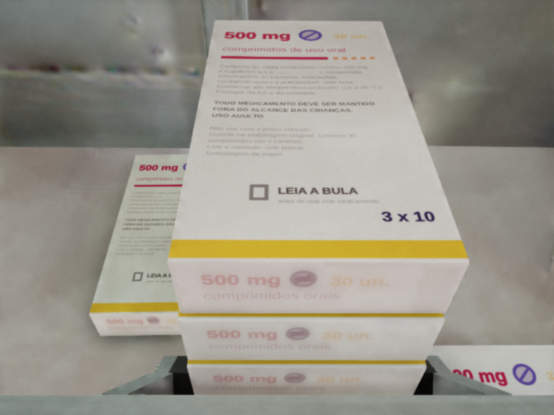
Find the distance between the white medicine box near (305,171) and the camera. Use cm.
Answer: 13.2 cm
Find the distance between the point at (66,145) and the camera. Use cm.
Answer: 41.9 cm
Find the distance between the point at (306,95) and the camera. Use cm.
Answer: 15.9 cm
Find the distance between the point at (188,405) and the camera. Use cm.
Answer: 11.7 cm
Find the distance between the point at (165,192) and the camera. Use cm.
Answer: 30.5 cm
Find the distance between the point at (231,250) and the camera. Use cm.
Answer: 11.1 cm
